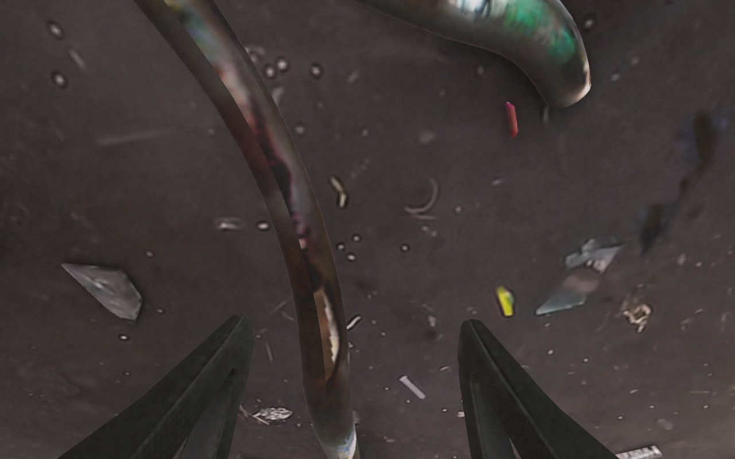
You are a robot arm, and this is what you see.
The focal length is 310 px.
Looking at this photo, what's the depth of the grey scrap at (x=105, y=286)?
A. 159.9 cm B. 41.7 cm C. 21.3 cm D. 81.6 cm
C

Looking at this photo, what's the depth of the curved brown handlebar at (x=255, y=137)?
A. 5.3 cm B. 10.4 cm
B

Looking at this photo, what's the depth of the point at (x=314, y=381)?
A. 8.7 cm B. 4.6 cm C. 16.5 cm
C

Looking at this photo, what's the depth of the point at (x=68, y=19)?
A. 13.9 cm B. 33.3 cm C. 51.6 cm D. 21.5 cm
A

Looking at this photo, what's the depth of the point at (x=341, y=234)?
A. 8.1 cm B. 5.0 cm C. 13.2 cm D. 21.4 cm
D

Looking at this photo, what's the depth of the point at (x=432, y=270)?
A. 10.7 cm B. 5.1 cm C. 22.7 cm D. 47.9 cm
C

